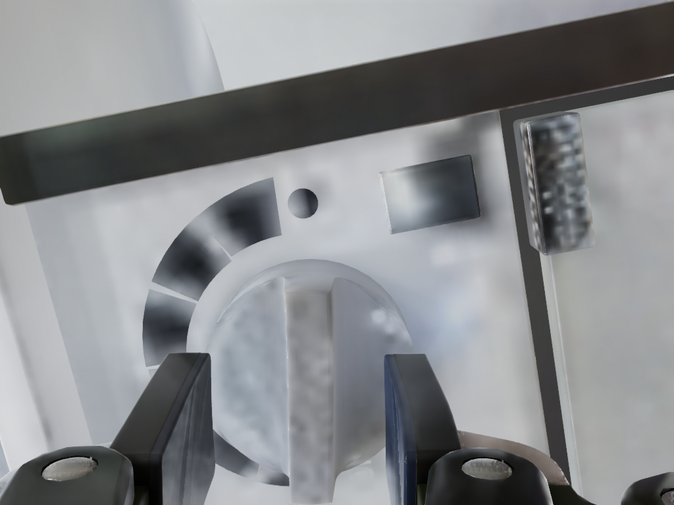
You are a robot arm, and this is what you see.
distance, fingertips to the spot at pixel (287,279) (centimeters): 2.3
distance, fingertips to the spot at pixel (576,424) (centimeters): 6.3
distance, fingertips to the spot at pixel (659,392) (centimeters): 7.7
